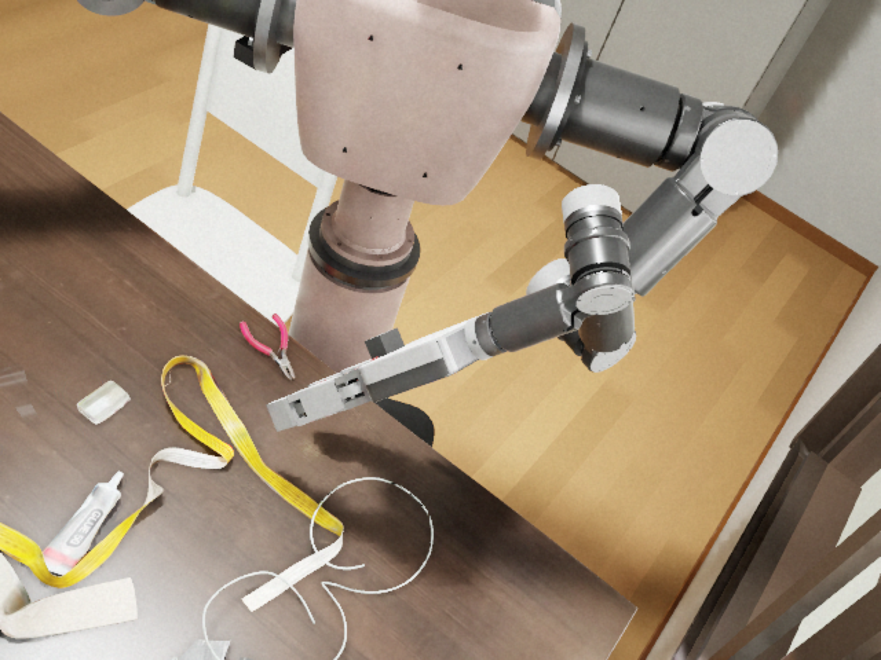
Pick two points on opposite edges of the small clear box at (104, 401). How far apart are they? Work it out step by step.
Actual span ≈ 5.7 cm
Edge pixels: (85, 415), (122, 389)
Span in the image = √((122 − 85)² + (415 − 389)²) = 45 px
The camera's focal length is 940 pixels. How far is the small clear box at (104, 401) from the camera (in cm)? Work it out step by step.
Depth = focal length × actual span ÷ span in the image = 940 × 5.7 ÷ 45 = 119.1 cm
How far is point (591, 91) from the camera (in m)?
1.103
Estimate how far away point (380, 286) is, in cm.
132.4
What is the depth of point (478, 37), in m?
1.015
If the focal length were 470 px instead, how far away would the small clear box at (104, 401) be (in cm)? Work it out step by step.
Depth = focal length × actual span ÷ span in the image = 470 × 5.7 ÷ 45 = 59.5 cm
